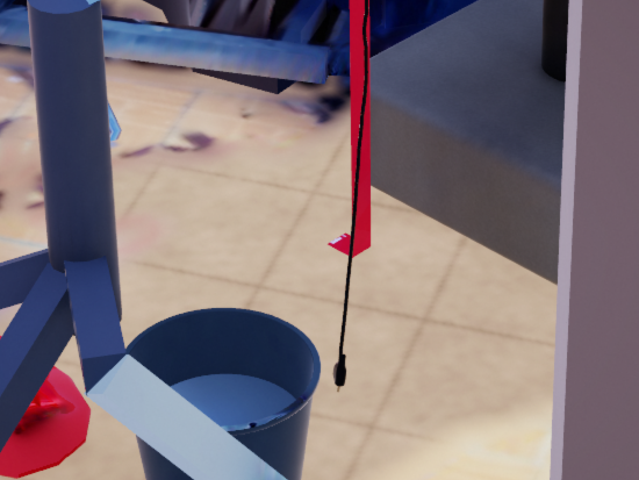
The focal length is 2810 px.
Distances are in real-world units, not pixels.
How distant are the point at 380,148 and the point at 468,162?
213mm

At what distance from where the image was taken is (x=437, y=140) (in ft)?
15.29

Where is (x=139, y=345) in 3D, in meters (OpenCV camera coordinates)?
(-0.269, 0.158, 4.217)

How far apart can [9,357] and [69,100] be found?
0.39 m

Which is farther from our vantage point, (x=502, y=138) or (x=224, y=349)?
(x=502, y=138)

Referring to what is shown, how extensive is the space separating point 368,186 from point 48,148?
0.94m

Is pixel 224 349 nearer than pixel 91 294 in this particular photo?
No

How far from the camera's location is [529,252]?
181.50 inches

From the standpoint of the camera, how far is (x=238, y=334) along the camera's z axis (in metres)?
4.29

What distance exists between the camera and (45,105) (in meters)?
3.86

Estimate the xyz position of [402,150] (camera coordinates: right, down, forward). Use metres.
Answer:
(0.140, -0.151, 4.739)

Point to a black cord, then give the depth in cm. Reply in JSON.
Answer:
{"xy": [340, 381], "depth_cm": 435.9}

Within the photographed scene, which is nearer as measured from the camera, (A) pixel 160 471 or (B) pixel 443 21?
(A) pixel 160 471

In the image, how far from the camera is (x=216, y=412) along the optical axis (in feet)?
13.93

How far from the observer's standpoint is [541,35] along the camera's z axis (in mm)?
4863

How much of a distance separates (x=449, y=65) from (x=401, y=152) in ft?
0.58

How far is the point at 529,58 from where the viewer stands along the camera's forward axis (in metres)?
4.80

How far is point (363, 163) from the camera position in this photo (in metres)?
4.69
